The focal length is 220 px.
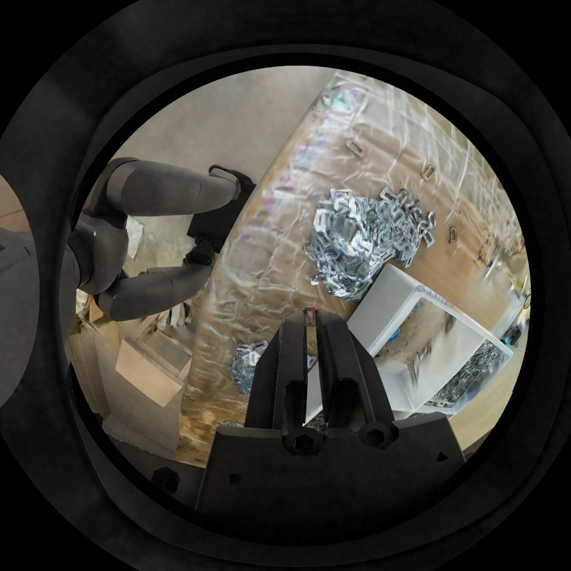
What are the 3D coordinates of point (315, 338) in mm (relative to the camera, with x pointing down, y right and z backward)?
(37, 21, -150)

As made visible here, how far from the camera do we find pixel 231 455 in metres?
0.021

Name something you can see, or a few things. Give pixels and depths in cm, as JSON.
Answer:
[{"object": "stool", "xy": [134, 357], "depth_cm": 68.3}]

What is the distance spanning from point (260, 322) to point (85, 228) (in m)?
0.308

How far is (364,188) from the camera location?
10.6 cm

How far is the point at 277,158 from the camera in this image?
0.102 metres

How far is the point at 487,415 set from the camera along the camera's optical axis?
0.870 ft

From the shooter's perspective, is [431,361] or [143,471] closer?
[143,471]

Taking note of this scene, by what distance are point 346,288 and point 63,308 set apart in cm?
30.9

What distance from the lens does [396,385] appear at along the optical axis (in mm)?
152

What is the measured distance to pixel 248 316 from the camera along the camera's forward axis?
14.2 cm

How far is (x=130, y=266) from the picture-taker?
1121 millimetres

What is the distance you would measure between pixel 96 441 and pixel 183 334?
144.3 centimetres

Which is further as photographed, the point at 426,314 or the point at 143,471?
the point at 426,314

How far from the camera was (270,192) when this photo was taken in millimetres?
108

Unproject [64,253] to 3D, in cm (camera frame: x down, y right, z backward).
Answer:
(-3.8, -26.2, -16.7)

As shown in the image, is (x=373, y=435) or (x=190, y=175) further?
(x=190, y=175)

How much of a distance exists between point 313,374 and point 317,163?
139 mm
